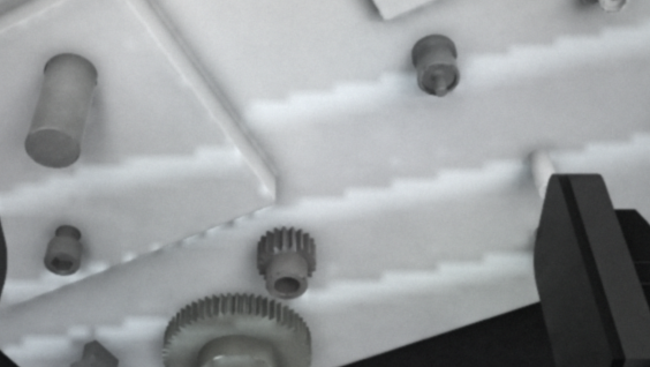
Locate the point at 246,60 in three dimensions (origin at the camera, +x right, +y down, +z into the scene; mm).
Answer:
(-26, -41, 338)

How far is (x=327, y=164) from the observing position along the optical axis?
1.214ft

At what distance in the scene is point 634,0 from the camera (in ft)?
1.074

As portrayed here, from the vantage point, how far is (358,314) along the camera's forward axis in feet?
1.401

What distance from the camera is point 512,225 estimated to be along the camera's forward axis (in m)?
0.394

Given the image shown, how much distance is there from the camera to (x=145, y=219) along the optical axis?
0.367m

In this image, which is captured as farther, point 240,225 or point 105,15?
point 240,225

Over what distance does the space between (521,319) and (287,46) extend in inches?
6.93

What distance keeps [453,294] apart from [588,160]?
8.4 centimetres

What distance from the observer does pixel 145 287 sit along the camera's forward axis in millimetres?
412

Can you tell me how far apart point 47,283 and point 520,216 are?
0.599 feet

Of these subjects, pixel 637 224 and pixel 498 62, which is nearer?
pixel 637 224

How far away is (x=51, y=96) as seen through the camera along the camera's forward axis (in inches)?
11.87

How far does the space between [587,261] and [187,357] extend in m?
0.309

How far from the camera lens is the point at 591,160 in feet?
1.225

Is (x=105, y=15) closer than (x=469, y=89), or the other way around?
(x=105, y=15)

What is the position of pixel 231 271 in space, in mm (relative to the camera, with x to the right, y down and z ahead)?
(-38, 35, 407)

